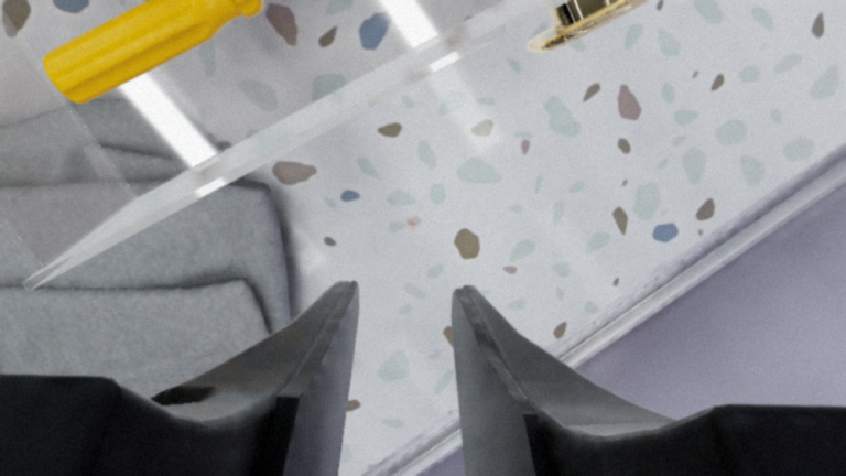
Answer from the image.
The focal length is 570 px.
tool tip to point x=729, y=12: 26 centimetres
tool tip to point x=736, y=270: 33 centimetres
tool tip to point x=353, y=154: 16 centimetres
